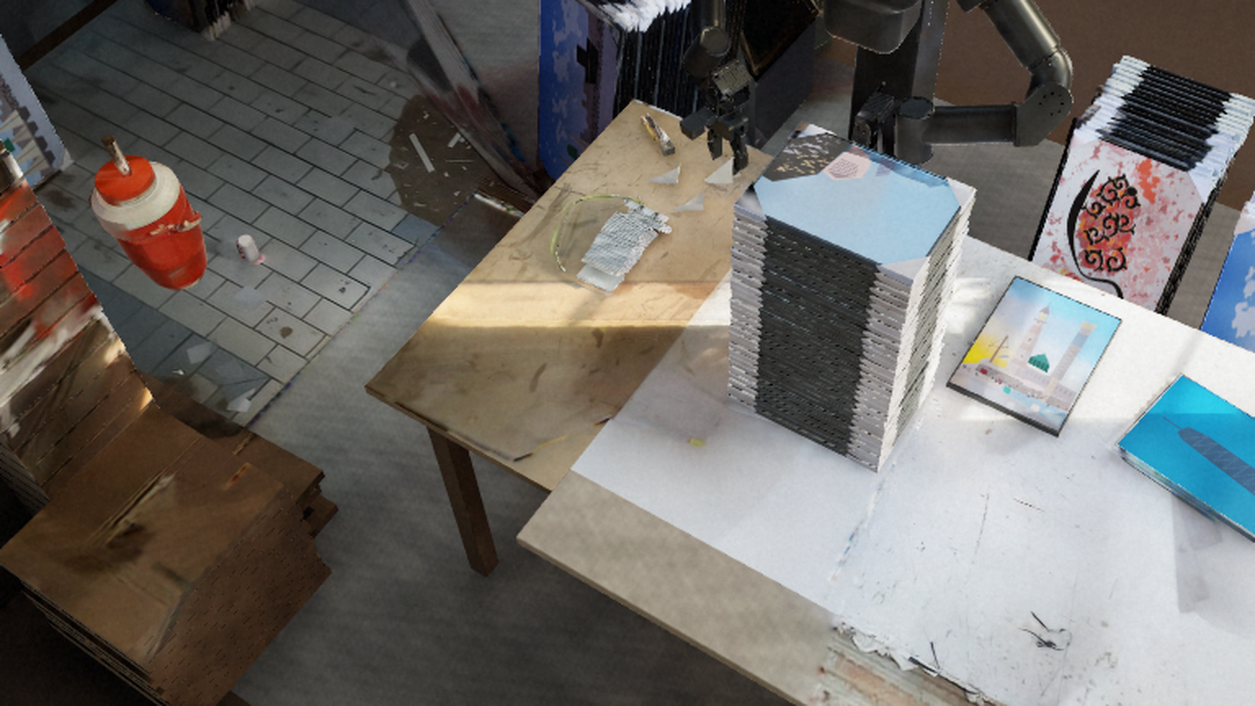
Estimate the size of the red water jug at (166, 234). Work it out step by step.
True span ≈ 31.5 cm
Opposite edges: (106, 161), (202, 277)
Span in the image = √((202 − 106)² + (277 − 161)²) = 151 px
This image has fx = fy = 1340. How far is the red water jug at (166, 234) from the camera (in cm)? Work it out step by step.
Depth = focal length × true span ÷ span in the image = 1340 × 31.5 ÷ 151 = 279.5 cm
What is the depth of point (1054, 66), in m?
2.556
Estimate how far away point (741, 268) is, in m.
2.480
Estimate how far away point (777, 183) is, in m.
2.391
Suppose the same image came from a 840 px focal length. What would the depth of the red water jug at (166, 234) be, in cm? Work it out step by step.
Depth = focal length × true span ÷ span in the image = 840 × 31.5 ÷ 151 = 175.2 cm
